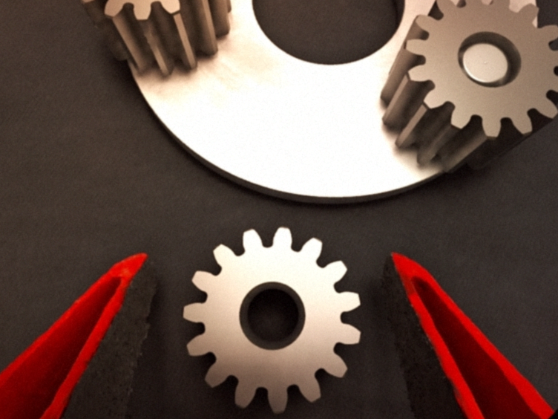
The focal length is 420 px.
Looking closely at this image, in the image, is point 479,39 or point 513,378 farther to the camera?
point 479,39

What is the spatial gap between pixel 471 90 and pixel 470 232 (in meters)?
0.047

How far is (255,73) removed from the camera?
0.437 ft

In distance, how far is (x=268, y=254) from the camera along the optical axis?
0.335ft

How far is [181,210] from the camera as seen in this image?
131 millimetres

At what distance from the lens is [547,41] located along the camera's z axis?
0.350 feet

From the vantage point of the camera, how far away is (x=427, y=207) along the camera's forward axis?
0.433 feet

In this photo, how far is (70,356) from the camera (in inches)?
3.36

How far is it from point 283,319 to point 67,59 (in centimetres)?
11.2

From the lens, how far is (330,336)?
0.321 feet

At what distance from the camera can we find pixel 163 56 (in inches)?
4.85

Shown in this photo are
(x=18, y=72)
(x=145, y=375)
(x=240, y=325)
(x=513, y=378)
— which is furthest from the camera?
(x=18, y=72)

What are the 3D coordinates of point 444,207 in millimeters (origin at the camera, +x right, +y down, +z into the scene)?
(52, -1, 132)

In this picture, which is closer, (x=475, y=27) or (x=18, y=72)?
(x=475, y=27)

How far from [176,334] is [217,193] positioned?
44 mm

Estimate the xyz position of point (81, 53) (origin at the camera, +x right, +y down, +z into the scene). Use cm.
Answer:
(-6.7, -5.3, 14.4)

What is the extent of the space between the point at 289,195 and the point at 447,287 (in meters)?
0.055
